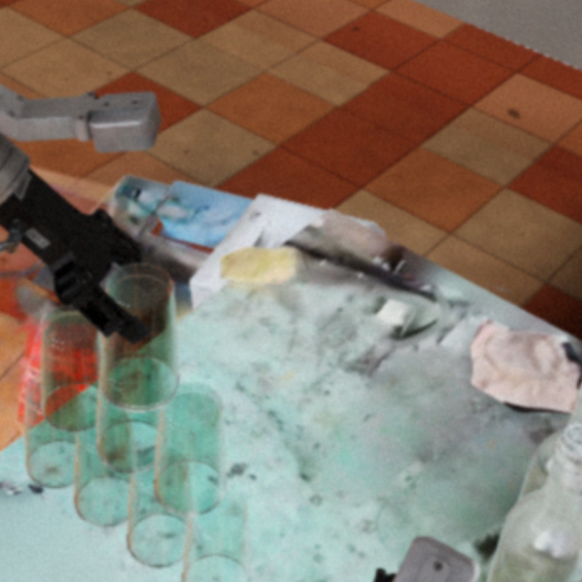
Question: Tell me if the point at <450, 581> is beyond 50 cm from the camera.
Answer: Yes

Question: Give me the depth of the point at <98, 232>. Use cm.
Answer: Depth: 88.2 cm.

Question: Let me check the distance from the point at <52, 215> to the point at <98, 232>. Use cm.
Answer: They're about 4.6 cm apart.

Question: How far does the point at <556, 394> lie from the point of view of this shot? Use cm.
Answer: 130.9 cm.

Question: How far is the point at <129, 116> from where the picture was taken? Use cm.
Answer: Looks like 77.5 cm.

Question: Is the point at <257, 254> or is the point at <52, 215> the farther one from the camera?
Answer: The point at <257, 254> sits farther back.

